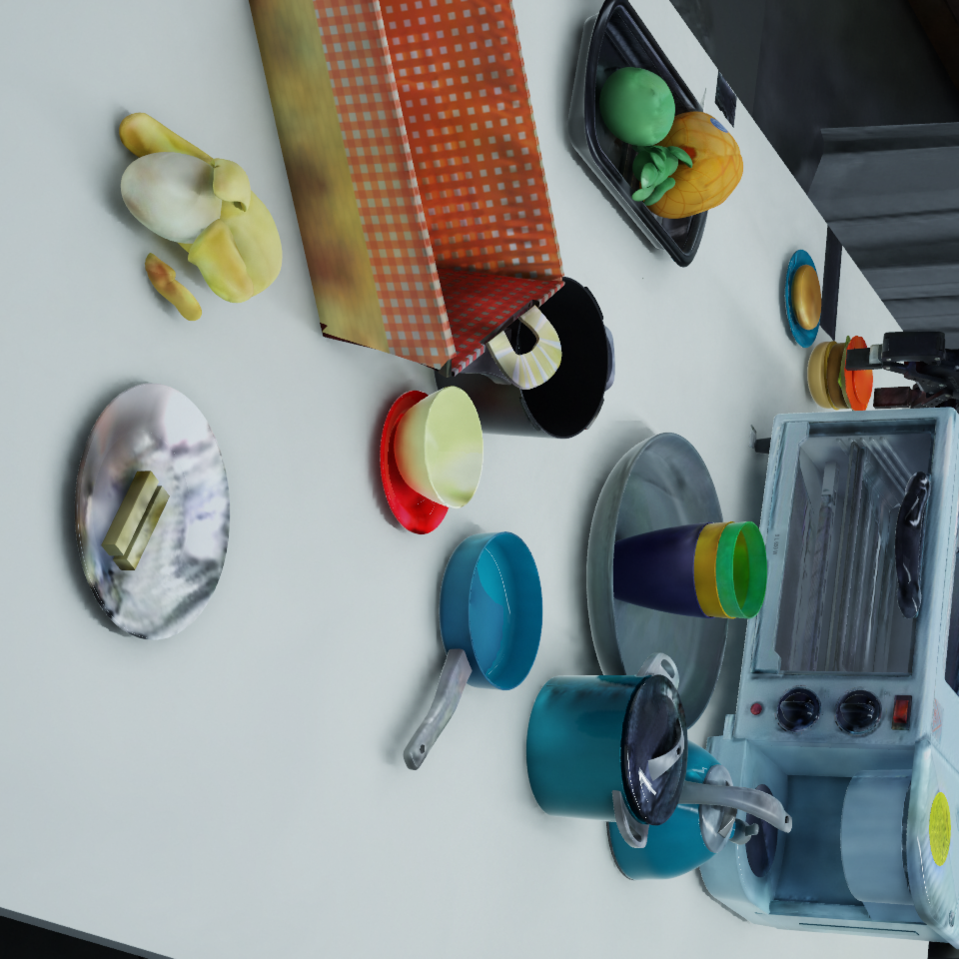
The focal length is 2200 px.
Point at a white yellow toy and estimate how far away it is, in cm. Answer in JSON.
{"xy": [164, 167], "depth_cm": 119.0}
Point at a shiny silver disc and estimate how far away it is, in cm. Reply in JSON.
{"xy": [172, 583], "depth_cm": 124.9}
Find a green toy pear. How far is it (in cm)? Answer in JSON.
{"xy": [642, 121], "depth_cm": 177.0}
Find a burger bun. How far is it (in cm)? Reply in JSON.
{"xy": [810, 291], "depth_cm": 219.3}
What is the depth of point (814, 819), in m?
2.012
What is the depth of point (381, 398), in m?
1.472
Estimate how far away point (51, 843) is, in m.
1.156
